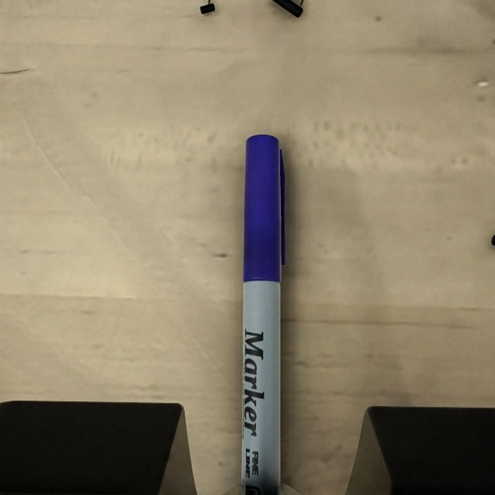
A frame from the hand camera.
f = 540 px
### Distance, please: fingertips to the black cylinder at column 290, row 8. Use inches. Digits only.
6.4

